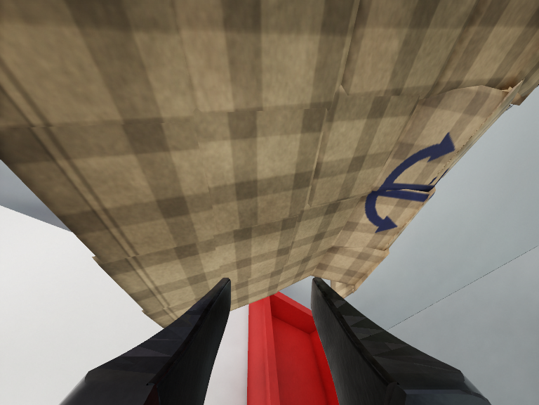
what's the forward distance to the point at (35, 369) from the fingertips along the gripper's axis
Report lengths in centimetres. Round it. -> Close to 6 cm.
How do I reposition the tool tip sideways and up or down so it's aimed at the point at (227, 199) in centimetres? Round it. -> Just 3 cm left and 6 cm up.
What is the separation between the fingertips and the point at (473, 20) in centimetres? Round it. -> It's 19 cm.
The point at (35, 369) is the target. How far do I shift sideways and vertically to align in centimetres? Round it. -> Just 27 cm left and 14 cm down.
How far off is the point at (227, 199) from whoever took this picture in centimetres? Round it. -> I'd estimate 11 cm.
